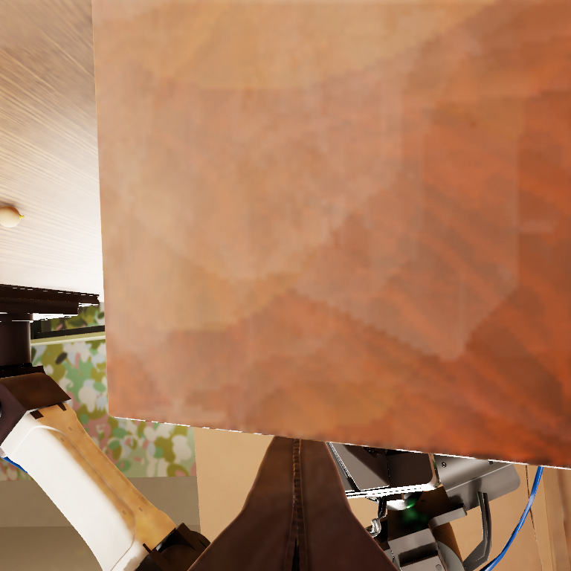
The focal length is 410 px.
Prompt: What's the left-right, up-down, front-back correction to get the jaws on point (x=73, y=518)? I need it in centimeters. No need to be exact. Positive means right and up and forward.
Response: [-23, -32, +20]

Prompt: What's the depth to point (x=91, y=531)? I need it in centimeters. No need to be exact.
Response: 41

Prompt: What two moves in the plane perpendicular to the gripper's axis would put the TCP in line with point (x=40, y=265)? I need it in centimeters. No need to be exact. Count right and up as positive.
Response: [-25, -7]

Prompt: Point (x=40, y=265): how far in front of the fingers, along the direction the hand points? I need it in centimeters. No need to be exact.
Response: 28

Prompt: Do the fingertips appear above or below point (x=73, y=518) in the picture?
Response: above

